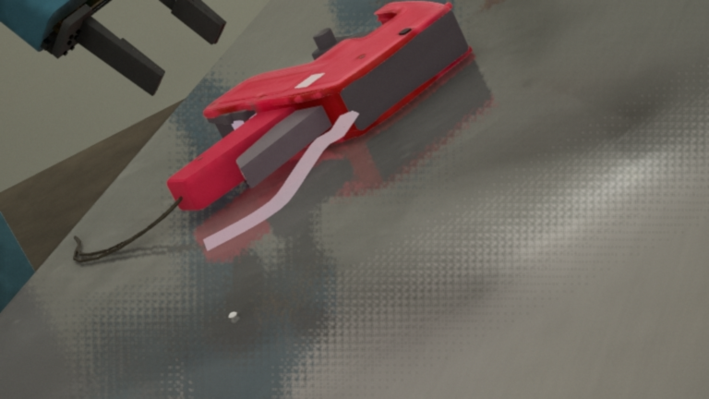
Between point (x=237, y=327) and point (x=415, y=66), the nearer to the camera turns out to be point (x=237, y=327).
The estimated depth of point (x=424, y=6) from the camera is 137.3 cm.
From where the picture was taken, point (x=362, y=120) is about 130.7 cm away.
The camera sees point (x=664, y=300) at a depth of 90.7 cm.
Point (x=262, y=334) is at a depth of 108.4 cm.
